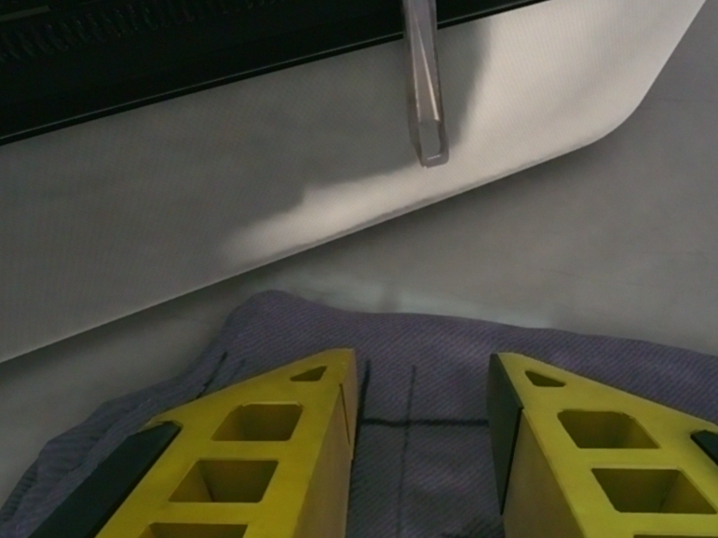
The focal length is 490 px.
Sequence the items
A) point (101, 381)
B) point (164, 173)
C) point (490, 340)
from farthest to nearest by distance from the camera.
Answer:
point (101, 381)
point (490, 340)
point (164, 173)

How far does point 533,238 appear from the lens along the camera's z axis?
16.9 cm

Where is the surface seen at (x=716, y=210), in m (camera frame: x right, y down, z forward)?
(0.133, -0.022, 0.173)

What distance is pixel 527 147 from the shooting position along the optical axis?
0.149 metres

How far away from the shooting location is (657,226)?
0.170 m

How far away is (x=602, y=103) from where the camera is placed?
14.6 cm

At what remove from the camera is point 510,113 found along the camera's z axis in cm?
13.0

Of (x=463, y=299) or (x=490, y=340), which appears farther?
(x=463, y=299)

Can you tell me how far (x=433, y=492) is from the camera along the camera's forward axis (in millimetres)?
108

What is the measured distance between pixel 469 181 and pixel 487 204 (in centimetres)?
2.8

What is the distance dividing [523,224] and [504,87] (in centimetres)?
6.5

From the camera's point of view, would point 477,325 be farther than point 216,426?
Yes

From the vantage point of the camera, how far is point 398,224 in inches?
6.87

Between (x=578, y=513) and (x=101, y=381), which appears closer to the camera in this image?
(x=578, y=513)

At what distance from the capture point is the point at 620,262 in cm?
16.3

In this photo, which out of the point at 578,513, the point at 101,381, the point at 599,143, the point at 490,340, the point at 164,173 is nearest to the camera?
the point at 578,513

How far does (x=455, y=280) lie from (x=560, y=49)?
0.076 metres

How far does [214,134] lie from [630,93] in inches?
5.08

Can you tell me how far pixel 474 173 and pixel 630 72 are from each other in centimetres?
5.4

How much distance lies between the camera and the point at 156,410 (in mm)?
114

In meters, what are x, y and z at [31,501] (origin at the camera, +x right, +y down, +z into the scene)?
(-0.066, 0.047, 0.105)

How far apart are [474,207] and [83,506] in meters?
0.151

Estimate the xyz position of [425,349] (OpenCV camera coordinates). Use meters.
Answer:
(0.017, 0.020, 0.124)
